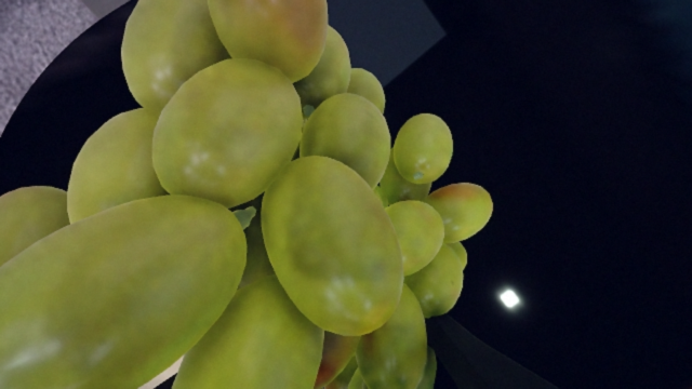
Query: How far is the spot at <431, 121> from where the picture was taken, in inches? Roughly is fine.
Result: 4 in.
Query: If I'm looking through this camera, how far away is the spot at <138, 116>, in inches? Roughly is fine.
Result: 2 in.
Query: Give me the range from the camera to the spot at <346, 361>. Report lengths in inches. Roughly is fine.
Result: 3 in.
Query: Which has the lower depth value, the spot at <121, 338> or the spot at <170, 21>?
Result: The spot at <121, 338>.
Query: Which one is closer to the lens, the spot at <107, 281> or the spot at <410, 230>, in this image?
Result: The spot at <107, 281>.
